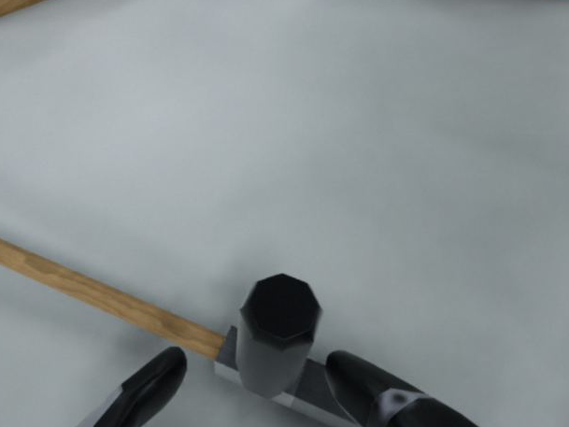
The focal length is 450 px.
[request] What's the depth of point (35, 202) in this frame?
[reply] 22.3 cm
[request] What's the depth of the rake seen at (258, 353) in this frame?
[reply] 12.6 cm
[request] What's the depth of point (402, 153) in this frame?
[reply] 25.6 cm
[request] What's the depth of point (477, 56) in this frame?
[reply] 31.8 cm
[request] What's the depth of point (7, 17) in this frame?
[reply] 32.7 cm
